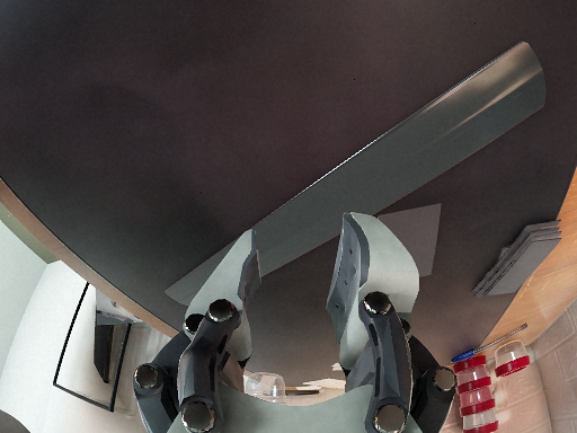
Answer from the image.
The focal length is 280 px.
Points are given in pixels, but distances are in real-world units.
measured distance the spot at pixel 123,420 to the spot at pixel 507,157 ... 113.3 centimeters.
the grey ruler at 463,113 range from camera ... 10.2 centimeters.
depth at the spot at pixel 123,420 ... 66.5 centimeters.
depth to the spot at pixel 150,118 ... 11.5 centimeters.
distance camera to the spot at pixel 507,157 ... 11.8 centimeters.
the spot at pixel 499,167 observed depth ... 12.3 centimeters.
